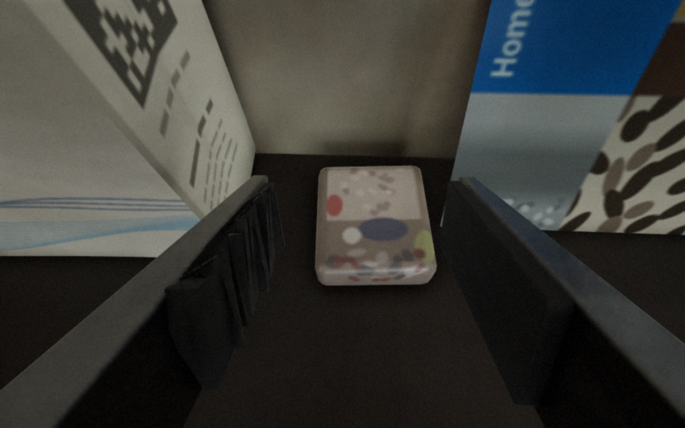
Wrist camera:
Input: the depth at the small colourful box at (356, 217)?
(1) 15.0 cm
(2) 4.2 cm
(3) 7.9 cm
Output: (1) 15.0 cm
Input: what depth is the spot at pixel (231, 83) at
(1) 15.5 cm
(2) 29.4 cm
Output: (1) 15.5 cm
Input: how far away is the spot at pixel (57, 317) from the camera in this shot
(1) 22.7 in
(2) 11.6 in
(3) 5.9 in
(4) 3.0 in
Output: (3) 5.9 in
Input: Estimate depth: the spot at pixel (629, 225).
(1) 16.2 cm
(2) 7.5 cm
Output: (1) 16.2 cm
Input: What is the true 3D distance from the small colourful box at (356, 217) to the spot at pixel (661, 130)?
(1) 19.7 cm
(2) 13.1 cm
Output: (2) 13.1 cm
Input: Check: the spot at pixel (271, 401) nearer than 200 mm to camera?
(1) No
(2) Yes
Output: (2) Yes
